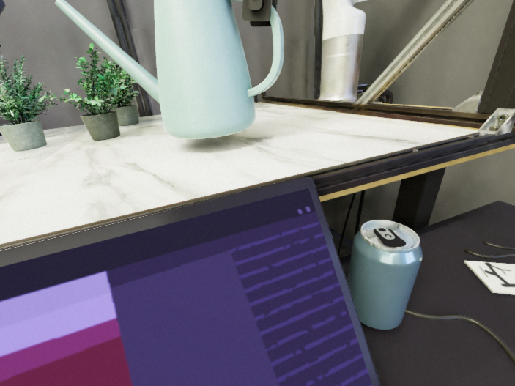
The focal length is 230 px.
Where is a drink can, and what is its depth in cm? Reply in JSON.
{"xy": [378, 255], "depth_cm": 23.6}
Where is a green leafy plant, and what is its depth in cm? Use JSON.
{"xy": [105, 129], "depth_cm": 47.4}
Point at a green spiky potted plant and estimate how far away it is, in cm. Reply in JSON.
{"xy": [19, 132], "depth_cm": 44.0}
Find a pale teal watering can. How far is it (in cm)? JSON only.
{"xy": [195, 104], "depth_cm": 27.8}
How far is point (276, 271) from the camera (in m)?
0.176
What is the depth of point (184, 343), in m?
0.153
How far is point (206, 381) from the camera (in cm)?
15.1
